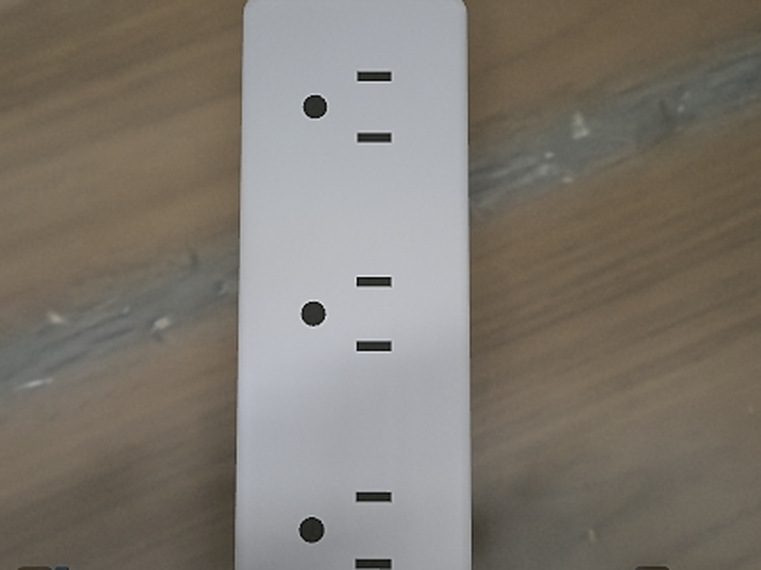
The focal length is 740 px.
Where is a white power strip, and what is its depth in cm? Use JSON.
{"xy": [332, 85], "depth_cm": 15.0}
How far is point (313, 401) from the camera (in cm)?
14.5
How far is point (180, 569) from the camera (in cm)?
18.8
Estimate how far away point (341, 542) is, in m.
0.143
